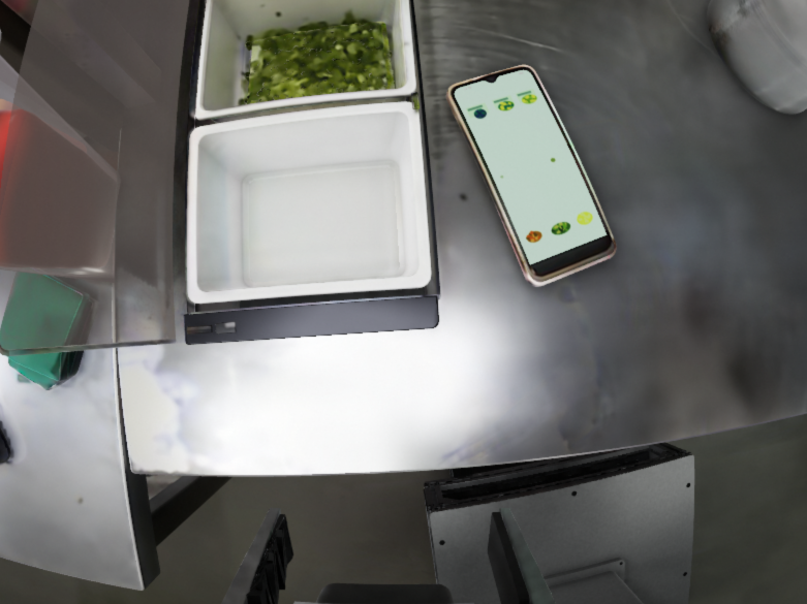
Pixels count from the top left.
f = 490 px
- I need the distance between the fingertips and the smartphone at 558,193.
- 0.270m
- How far should the hand move laterally to line up with the white rectangular container at 296,204?
- left: 0.065m
- From the fingertips, how far forward (along the gripper axis) is the surface at 88,488?
- 0.200m
- the move, not forward, that aims the claw at the surface at 13,3?
- left: 0.218m, up: 0.255m
- Work out how far the white rectangular container at 296,204 is from the camera's viewpoint.
- 0.324m
- Which way to the surface at 88,488 from the tool tip, left or right?
- left
- Starting from the current fingertip position, how should the arm move in the gripper frame to reach the surface at 641,325?
- right: 0.192m, up: 0.038m, forward: 0.189m
